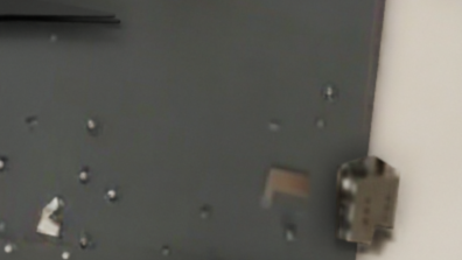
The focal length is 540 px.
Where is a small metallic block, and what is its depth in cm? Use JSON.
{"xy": [355, 196], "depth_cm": 13.4}
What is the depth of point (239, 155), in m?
0.138
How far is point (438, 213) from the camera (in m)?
0.140
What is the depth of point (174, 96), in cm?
13.8
